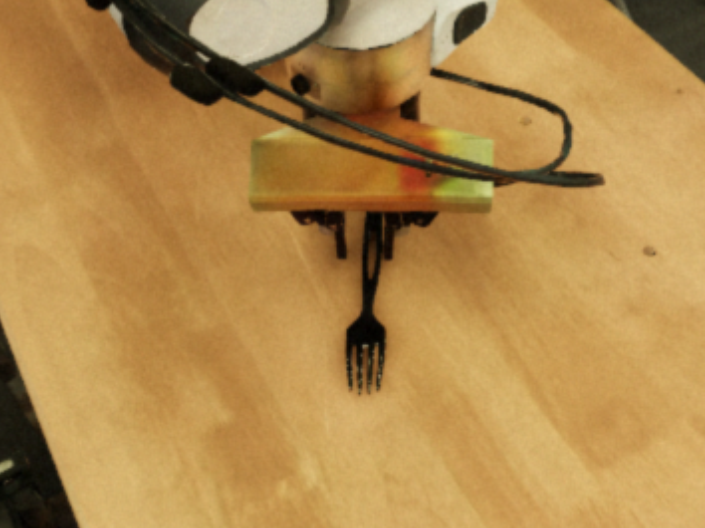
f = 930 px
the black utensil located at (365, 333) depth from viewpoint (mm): 647
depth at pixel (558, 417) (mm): 616
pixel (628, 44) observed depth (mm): 834
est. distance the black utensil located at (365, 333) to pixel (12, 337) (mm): 260
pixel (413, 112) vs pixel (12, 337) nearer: pixel (413, 112)
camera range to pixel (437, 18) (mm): 525
